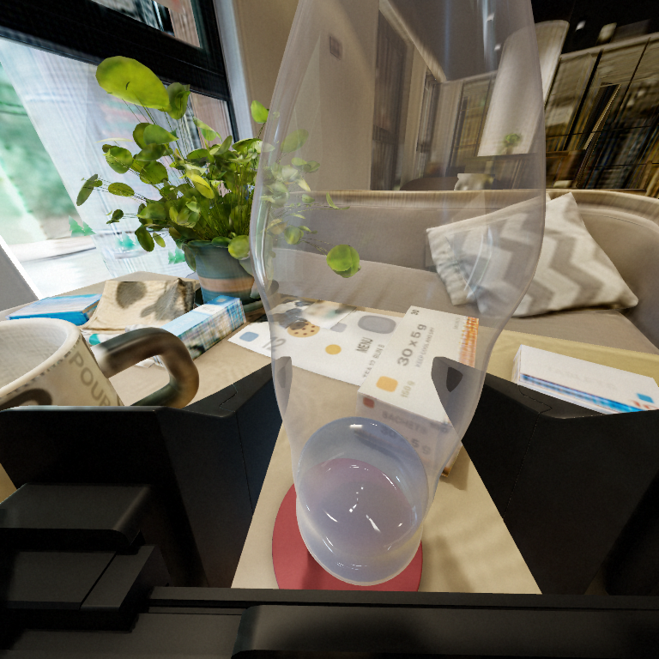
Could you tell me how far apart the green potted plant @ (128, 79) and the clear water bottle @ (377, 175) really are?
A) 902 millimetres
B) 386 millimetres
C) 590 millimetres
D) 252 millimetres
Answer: B)
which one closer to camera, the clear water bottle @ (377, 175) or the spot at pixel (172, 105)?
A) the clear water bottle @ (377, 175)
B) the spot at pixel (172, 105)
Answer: A)
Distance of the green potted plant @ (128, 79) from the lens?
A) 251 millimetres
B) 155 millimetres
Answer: A)
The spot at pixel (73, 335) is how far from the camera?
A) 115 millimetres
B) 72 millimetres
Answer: A)
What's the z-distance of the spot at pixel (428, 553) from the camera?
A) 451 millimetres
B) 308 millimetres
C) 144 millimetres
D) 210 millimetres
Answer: C)
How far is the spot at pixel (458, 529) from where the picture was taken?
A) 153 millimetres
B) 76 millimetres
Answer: A)
